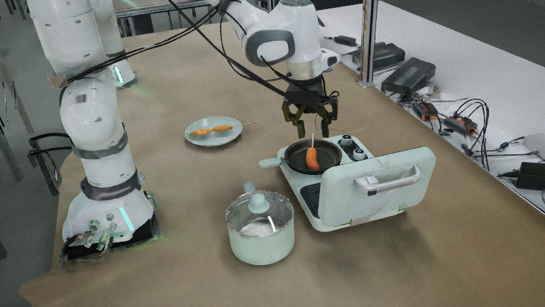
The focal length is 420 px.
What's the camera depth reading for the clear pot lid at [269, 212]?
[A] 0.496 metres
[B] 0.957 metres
B
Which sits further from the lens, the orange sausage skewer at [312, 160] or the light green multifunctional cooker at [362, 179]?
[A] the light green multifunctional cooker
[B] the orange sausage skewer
B
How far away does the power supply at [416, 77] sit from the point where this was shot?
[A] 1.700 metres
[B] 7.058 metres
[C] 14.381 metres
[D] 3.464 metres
A
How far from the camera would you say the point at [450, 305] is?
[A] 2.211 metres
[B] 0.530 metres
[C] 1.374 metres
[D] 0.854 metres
D
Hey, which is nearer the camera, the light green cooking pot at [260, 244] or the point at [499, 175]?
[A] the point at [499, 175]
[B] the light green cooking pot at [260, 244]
B
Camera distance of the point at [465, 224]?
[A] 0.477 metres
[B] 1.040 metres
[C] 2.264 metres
B
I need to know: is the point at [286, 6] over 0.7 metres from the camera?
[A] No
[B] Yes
B
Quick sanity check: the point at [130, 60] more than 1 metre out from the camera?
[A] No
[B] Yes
B
